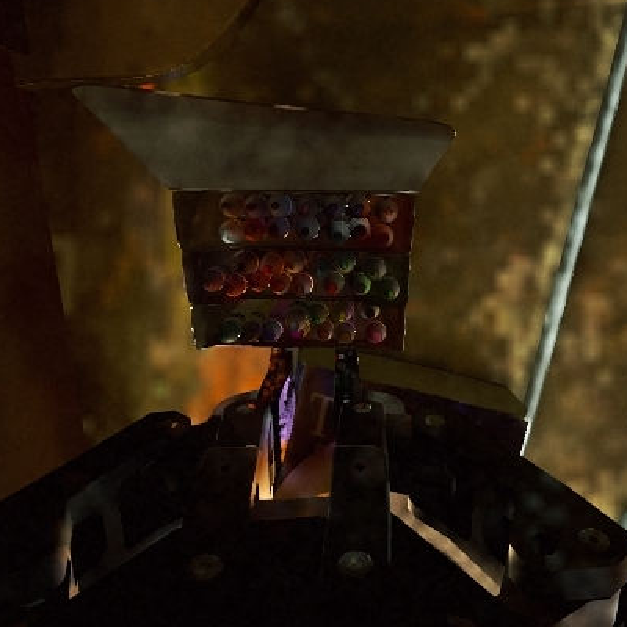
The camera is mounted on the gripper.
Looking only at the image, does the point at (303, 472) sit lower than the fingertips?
Yes.
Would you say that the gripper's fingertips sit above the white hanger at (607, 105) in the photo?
No.
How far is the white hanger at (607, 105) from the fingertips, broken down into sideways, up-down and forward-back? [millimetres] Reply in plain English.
The fingertips need to go 132 mm to the right, 81 mm up and 116 mm forward.
